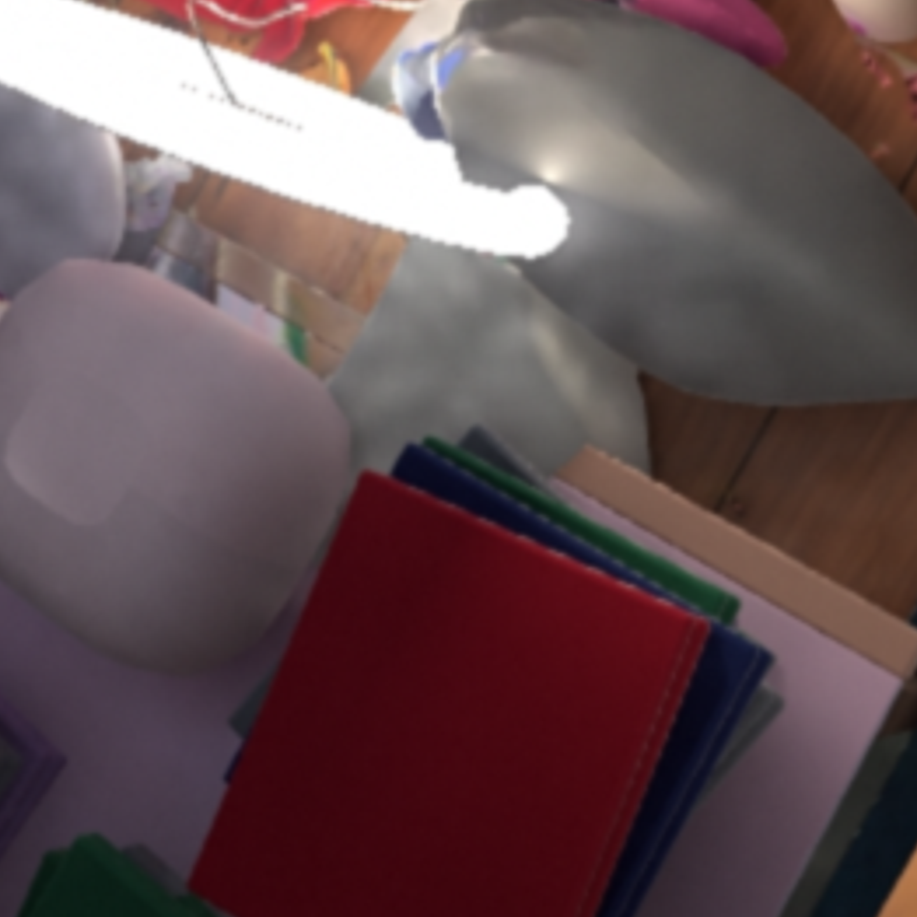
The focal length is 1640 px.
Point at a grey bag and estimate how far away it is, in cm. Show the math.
Location: (712, 278)
Endpoints: (599, 342), (785, 87)
Span in the image = sqrt((785 - 599)^2 + (342 - 87)^2) = 316 px
Actual span: about 26.6 cm
Distance from the camera = focal length * actual span / span in the image = 1640 * 26.6 / 316 = 138.1 cm
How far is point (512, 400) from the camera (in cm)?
130.3
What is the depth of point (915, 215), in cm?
137.4
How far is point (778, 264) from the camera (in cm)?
125.8
